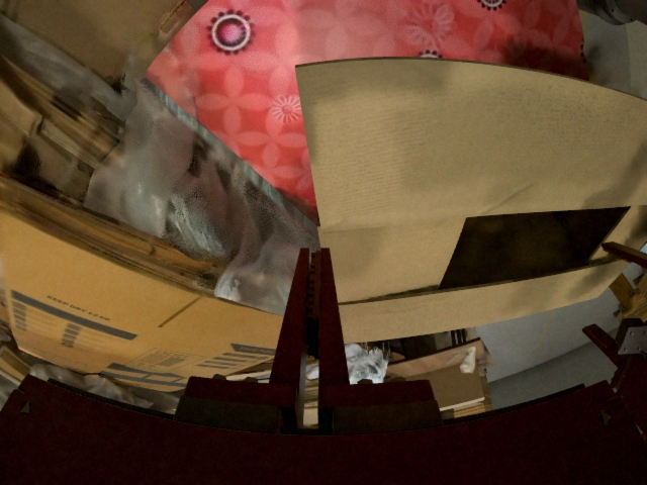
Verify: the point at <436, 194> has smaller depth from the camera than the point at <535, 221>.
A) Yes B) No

A

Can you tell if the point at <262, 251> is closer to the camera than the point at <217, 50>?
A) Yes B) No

B

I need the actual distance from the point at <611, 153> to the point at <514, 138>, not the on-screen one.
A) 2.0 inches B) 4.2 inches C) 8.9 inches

B

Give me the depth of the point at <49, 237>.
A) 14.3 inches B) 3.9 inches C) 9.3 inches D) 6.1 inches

C

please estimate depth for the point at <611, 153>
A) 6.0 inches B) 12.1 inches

A

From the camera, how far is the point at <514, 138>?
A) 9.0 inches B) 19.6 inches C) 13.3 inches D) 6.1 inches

D

